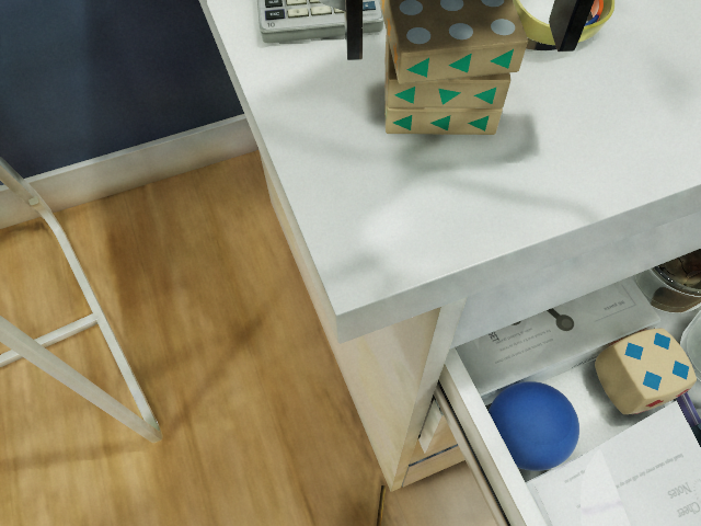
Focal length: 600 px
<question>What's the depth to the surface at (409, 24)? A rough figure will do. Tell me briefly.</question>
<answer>26 cm, roughly.</answer>
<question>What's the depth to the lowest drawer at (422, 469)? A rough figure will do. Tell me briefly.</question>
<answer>84 cm, roughly.</answer>
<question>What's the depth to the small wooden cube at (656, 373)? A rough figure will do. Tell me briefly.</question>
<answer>44 cm, roughly.</answer>
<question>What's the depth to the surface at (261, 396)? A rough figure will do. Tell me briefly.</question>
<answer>101 cm, roughly.</answer>
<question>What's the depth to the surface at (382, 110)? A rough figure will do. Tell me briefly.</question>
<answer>31 cm, roughly.</answer>
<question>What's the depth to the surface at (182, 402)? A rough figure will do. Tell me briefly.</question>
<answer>100 cm, roughly.</answer>
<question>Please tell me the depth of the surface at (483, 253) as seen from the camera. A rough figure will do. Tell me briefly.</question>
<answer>27 cm.</answer>
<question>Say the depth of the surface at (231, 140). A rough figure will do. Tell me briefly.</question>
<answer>Somewhere near 121 cm.</answer>
